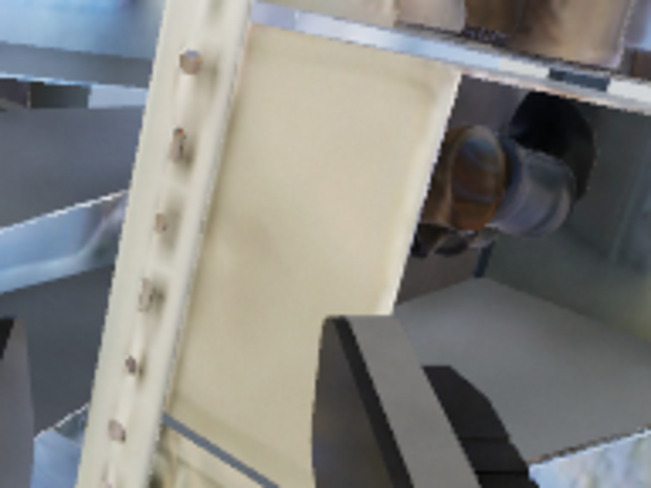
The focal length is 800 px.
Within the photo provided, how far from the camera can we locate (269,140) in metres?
0.226

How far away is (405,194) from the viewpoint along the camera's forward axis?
0.206 m

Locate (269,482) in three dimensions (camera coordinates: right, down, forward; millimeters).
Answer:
(-18, 72, 246)

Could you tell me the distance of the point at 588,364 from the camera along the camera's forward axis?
420mm

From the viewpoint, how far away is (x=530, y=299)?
0.506 meters

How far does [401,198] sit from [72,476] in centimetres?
42.5

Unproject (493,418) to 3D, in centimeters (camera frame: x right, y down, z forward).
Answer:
(1.5, 1.6, 7.8)

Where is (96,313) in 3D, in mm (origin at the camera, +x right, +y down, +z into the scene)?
(-156, 47, 525)

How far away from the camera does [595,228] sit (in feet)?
1.623

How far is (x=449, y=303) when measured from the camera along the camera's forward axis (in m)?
0.455

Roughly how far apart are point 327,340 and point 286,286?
143 mm

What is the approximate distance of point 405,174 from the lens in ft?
0.675

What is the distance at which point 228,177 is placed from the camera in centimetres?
23.5

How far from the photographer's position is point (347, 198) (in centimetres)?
21.5
